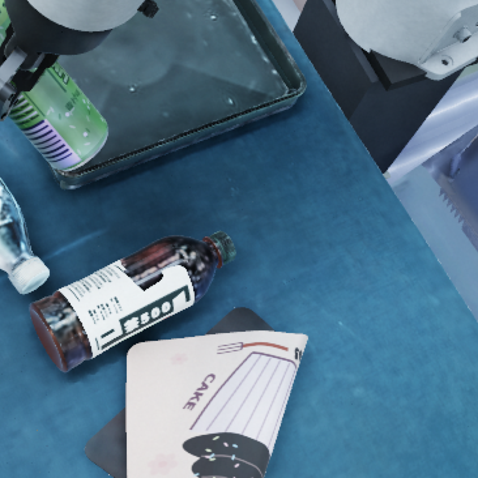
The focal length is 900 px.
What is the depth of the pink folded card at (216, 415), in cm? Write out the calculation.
Actual span ≈ 13.5 cm
Edges: (126, 387), (276, 434)
Span in the image = √((276 − 126)² + (434 − 387)²) = 157 px
Depth = focal length × actual span / span in the image = 900 × 13.5 / 157 = 77.4 cm
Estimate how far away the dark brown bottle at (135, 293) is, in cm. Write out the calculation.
Actual span ≈ 18.0 cm
Edges: (40, 341), (219, 251)
Span in the image = √((219 − 40)² + (341 − 251)²) = 200 px
Depth = focal length × actual span / span in the image = 900 × 18.0 / 200 = 81.0 cm
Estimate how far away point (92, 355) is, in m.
0.78
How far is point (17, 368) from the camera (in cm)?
80.3
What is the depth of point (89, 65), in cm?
94.2
